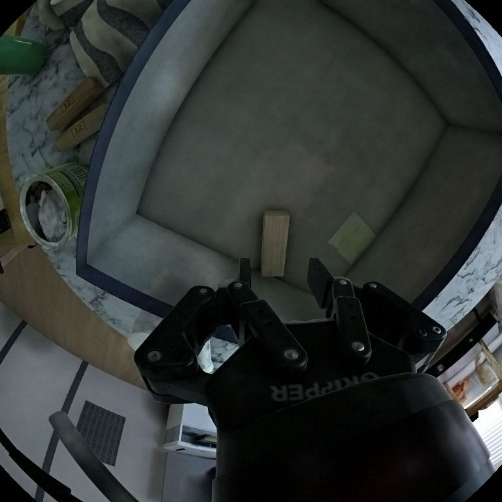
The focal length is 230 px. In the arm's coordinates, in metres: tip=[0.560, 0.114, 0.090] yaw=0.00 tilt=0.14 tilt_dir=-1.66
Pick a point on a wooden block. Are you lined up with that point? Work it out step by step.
Wooden block: at (276, 250)
Going straight down, the gripper lands at: (269, 230)
Gap right in the image ≈ 0.009 m
Gap up in the image ≈ -0.022 m
Image right, in the arm's axes = (cos(yaw), sin(yaw)) = (cos(0.00), sin(0.00)) = (1.000, 0.000)
Image up, in the arm's axes = (-sin(yaw), cos(yaw)) = (0.000, 1.000)
Move = gap right × image right + gap up × image up = 0.009 × (1.000, 0.000) + (-0.022) × (0.000, 1.000) = (0.009, -0.022) m
Goal = tip + move = (0.560, 0.114) + (0.009, -0.022) = (0.569, 0.092) m
Distance to move = √(0.009² + (-0.022)²) = 0.024 m
Lined up (within 0.02 m)? 0.024 ≥ 0.02, so no
